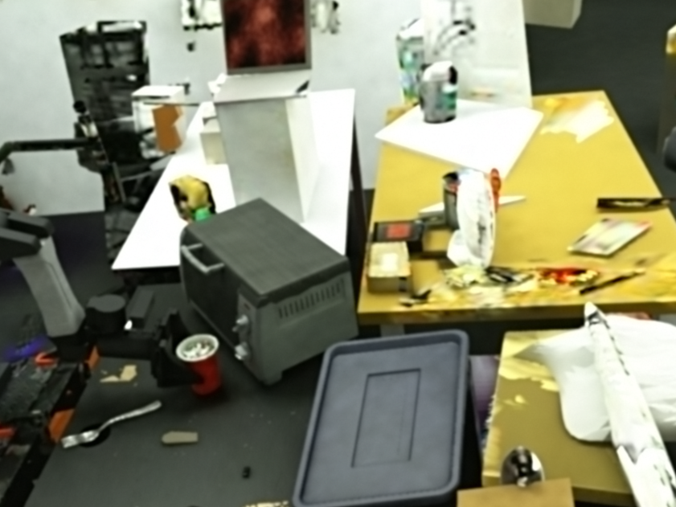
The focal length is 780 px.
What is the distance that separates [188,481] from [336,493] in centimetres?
31.4

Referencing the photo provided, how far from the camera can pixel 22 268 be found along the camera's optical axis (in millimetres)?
1382

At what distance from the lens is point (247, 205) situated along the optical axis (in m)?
1.75

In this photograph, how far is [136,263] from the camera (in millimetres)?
2072

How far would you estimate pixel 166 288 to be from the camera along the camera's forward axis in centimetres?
188.4

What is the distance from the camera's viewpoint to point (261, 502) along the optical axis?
125.7 centimetres

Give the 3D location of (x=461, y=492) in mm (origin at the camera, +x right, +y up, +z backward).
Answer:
(150, -290, -941)

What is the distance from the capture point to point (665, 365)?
1117 millimetres

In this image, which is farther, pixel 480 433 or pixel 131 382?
pixel 131 382

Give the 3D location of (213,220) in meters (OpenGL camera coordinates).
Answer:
(-0.271, 0.072, -1.700)

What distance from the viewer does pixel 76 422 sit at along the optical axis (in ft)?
4.88

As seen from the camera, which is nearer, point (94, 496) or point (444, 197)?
point (94, 496)

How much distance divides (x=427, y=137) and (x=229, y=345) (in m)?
1.08

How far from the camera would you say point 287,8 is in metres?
2.01

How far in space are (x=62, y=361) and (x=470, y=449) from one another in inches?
35.79

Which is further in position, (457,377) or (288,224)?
(288,224)

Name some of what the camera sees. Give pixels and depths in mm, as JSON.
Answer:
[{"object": "blue plastic bin lid", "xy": [364, 446], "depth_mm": 1190}, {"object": "small cardboard box", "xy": [382, 263], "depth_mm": 1737}, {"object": "red plastic cup", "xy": [204, 363], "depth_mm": 1469}, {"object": "laptop", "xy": [256, 35], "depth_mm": 2049}, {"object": "grey toaster oven", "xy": [267, 299], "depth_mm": 1422}]

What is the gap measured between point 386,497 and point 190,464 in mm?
426
